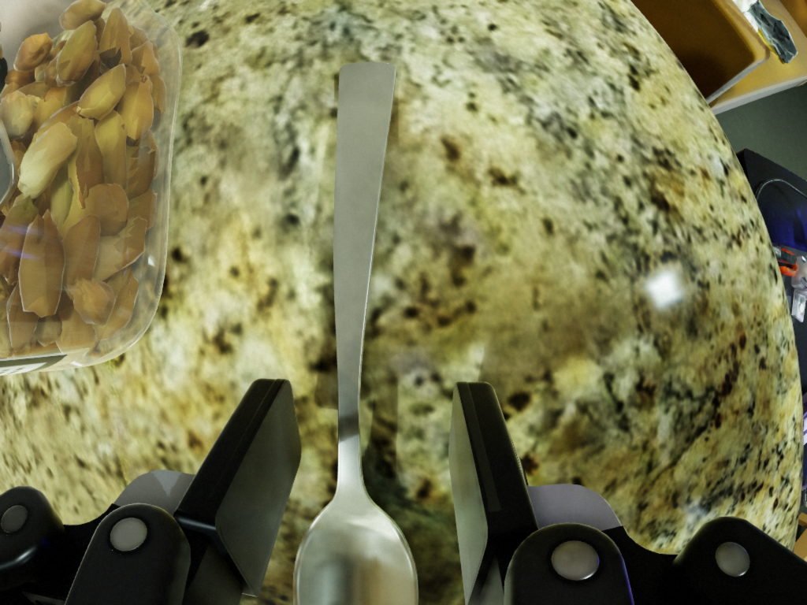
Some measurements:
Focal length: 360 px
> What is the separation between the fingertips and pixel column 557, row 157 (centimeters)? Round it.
~8 cm
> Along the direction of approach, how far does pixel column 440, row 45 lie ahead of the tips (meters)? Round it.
~0.05 m
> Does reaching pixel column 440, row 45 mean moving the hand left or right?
right
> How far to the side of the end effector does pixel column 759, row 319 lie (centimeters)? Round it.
right by 14 cm
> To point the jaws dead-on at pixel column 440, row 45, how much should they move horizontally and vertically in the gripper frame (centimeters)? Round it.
right by 2 cm; up by 9 cm
